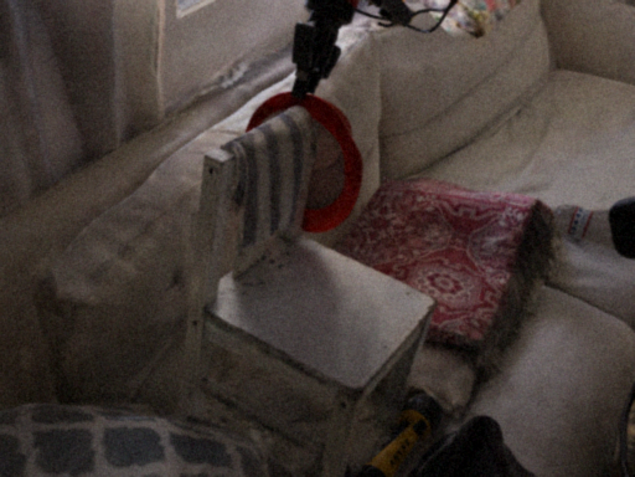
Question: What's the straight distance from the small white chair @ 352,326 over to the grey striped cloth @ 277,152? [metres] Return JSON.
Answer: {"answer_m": 0.3}

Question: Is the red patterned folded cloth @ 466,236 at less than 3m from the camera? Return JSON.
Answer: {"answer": true}

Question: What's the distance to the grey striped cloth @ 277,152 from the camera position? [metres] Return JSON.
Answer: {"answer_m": 1.1}

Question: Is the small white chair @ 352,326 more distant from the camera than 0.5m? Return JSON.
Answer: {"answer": true}

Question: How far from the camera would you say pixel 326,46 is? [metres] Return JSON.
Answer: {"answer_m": 1.2}

